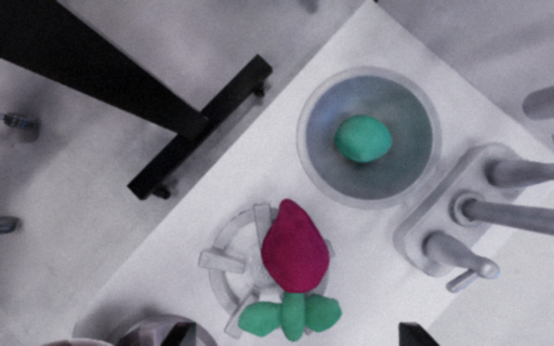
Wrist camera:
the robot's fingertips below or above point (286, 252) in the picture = below
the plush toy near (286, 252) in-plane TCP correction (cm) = left 0.1, up 0.7
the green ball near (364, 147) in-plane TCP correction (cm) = right 9.4, up 10.0
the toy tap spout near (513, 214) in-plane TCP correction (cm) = right 17.7, up 3.7
